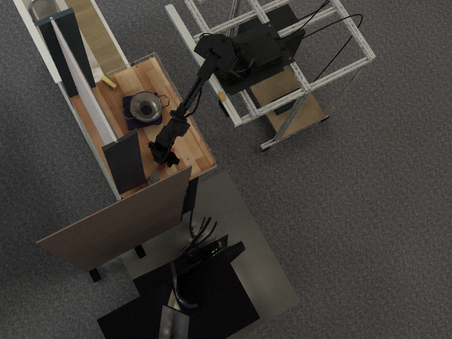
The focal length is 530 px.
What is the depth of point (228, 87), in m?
1.65
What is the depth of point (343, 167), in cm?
227.8
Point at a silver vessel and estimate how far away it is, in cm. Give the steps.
Location: (148, 103)
Edges: (143, 121), (148, 91)
Span in pixels = √((148 − 143)² + (121 − 91)²) = 30 px
True span ≈ 9.0 cm
Distance = focal length × true span / span in pixels = 530 × 9.0 / 30 = 159.0 cm
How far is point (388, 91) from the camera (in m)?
2.40
